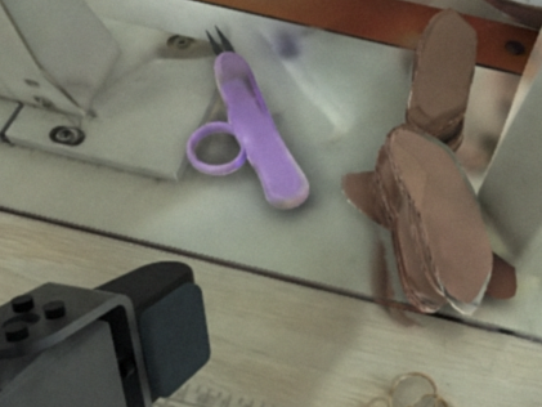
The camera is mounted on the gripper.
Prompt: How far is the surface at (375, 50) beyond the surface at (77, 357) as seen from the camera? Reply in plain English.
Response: My estimate is 27.2 cm.

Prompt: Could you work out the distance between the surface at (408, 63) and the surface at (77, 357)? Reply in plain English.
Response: Roughly 31.7 cm.

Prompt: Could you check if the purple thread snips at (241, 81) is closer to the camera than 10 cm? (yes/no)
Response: no

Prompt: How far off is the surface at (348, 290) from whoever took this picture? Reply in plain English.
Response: 29.9 cm, roughly.

